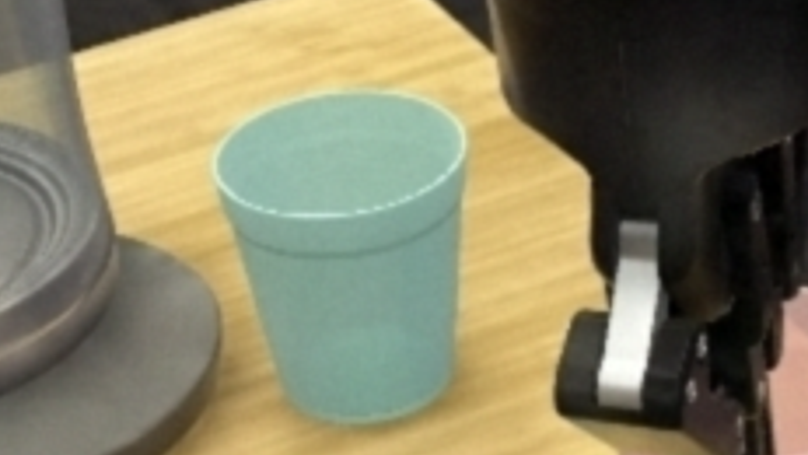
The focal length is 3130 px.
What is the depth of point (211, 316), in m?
1.001
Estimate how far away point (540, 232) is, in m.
1.055
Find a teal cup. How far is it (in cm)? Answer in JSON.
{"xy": [334, 327], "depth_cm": 94.2}
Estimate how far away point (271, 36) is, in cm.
119.3
